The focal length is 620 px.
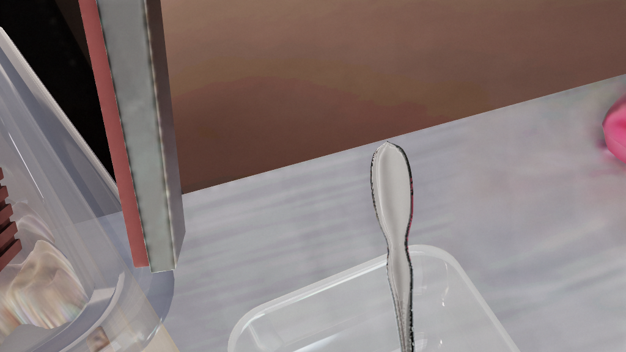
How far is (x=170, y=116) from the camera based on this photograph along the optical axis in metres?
0.129

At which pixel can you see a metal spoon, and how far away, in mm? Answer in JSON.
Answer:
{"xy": [390, 208], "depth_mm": 219}

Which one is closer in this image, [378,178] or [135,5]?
[135,5]

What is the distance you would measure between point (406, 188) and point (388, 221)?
1.5cm

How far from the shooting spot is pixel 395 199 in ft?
0.722

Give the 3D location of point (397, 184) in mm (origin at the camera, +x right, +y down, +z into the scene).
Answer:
(31, 3, 223)

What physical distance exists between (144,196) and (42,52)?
0.752m

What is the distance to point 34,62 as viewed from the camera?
788mm

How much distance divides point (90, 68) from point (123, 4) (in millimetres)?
771

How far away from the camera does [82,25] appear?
0.836 meters

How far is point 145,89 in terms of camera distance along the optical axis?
109 mm

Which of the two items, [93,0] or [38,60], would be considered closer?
[93,0]

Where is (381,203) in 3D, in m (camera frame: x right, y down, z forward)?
(0.025, 0.010, 0.221)

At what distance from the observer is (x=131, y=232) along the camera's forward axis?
0.117 meters

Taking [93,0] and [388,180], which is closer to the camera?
[93,0]

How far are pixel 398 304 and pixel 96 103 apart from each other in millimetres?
732

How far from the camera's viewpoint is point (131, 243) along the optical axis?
11.7 cm

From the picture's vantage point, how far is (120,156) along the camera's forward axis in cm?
11.3
